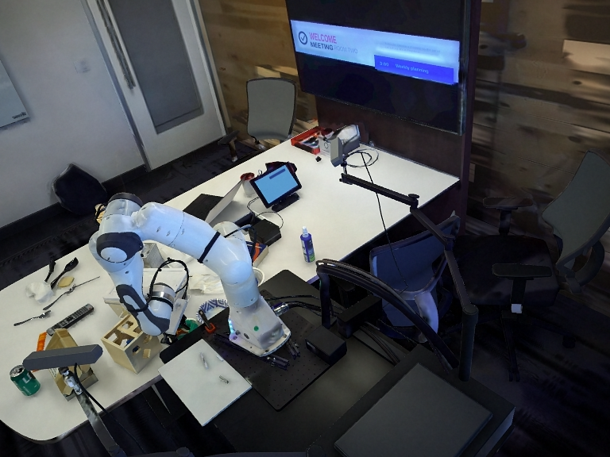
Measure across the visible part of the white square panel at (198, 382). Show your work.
Real span ≈ 18.5 cm
Opposite edges: (180, 398), (226, 361)
Span in pixels = √((226 − 180)² + (398 − 361)²) = 59 px
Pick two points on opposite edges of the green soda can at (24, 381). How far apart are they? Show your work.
Real span ≈ 12.9 cm
Opposite edges: (13, 367), (35, 393)
Span in pixels = √((35 − 13)² + (393 − 367)²) = 34 px
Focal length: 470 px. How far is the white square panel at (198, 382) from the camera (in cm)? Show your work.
Distance from the camera = focal length × real span ÷ span in pixels = 470 × 18.5 ÷ 59 = 147.4 cm
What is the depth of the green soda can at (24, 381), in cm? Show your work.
Distance from the camera = focal length × real span ÷ span in pixels = 470 × 12.9 ÷ 34 = 178.3 cm
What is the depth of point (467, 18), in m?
2.032
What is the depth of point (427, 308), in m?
2.188
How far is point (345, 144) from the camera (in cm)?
294.8
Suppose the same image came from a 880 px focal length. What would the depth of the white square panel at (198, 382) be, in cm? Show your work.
Distance from the camera = focal length × real span ÷ span in pixels = 880 × 18.5 ÷ 59 = 275.9 cm
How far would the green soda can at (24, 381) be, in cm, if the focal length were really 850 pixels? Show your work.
Distance from the camera = focal length × real span ÷ span in pixels = 850 × 12.9 ÷ 34 = 322.5 cm
